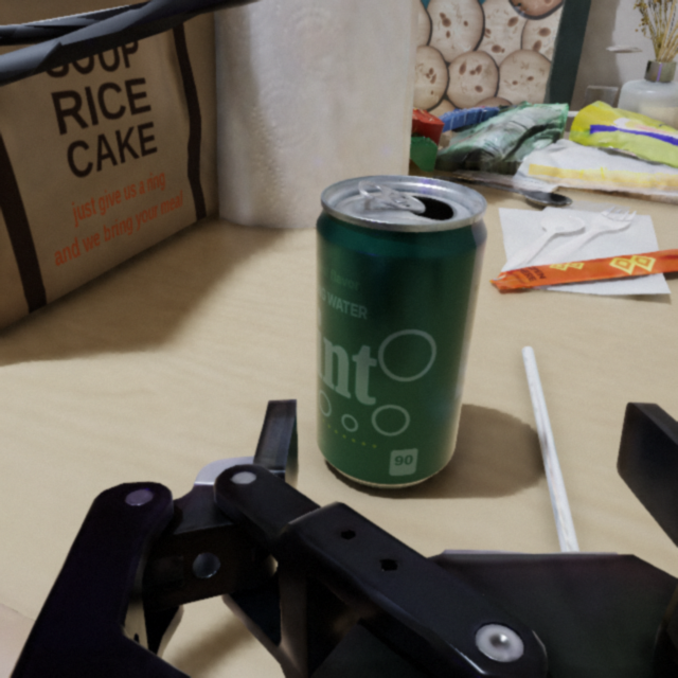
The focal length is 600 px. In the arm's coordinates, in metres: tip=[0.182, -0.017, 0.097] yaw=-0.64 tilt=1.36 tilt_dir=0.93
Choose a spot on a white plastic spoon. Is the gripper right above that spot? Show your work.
White plastic spoon: pixel (514, 264)
Spot straight below the gripper: (429, 551)
Offset right in the image ≈ 0.091 m
Offset up in the image ≈ 0.245 m
Image right, in the arm's axes = (cos(yaw), sin(yaw)) = (cos(-0.64), sin(-0.64)) = (0.802, -0.597)
Image up, in the arm's axes = (-sin(yaw), cos(yaw)) = (0.597, 0.802)
Move = offset right × image right + offset up × image up = 0.091 × (0.802, -0.597) + 0.245 × (0.597, 0.802) = (0.219, 0.142) m
Goal = tip + move = (0.182, -0.017) + (0.219, 0.142) = (0.401, 0.125) m
Distance to move = √(0.219² + 0.142²) = 0.261 m
Lined up (within 0.02 m)? 0.261 ≥ 0.02, so no
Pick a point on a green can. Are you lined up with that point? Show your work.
Green can: pixel (389, 331)
Spot straight below the gripper: (429, 551)
Offset right in the image ≈ -0.017 m
Offset up in the image ≈ 0.024 m
Image right, in the arm's axes = (cos(yaw), sin(yaw)) = (cos(-0.64), sin(-0.64)) = (0.802, -0.597)
Image up, in the arm's axes = (-sin(yaw), cos(yaw)) = (0.597, 0.802)
Move = offset right × image right + offset up × image up = -0.017 × (0.802, -0.597) + 0.024 × (0.597, 0.802) = (0.001, 0.029) m
Goal = tip + move = (0.182, -0.017) + (0.001, 0.029) = (0.183, 0.012) m
Distance to move = √(0.001² + 0.029²) = 0.029 m
Lined up (within 0.02 m)? 0.029 ≥ 0.02, so no
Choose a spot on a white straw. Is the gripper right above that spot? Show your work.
White straw: pixel (530, 360)
Spot straight below the gripper: (429, 551)
Offset right in the image ≈ 0.065 m
Offset up in the image ≈ 0.113 m
Image right, in the arm's axes = (cos(yaw), sin(yaw)) = (cos(-0.64), sin(-0.64)) = (0.802, -0.597)
Image up, in the arm's axes = (-sin(yaw), cos(yaw)) = (0.597, 0.802)
Move = offset right × image right + offset up × image up = 0.065 × (0.802, -0.597) + 0.113 × (0.597, 0.802) = (0.120, 0.052) m
Goal = tip + move = (0.182, -0.017) + (0.120, 0.052) = (0.302, 0.035) m
Distance to move = √(0.120² + 0.052²) = 0.131 m
Lined up (within 0.02 m)? 0.131 ≥ 0.02, so no
